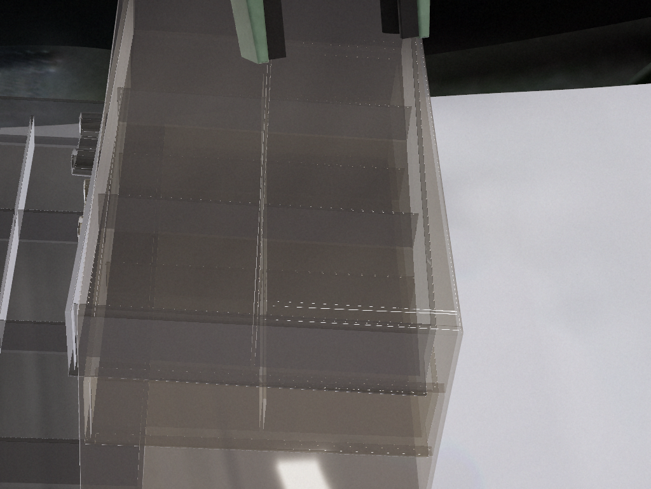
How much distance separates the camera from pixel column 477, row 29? Around 1.85 m.
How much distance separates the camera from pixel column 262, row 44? Around 0.64 m.
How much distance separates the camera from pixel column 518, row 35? Around 1.88 m.
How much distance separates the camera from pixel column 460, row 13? Around 1.82 m.
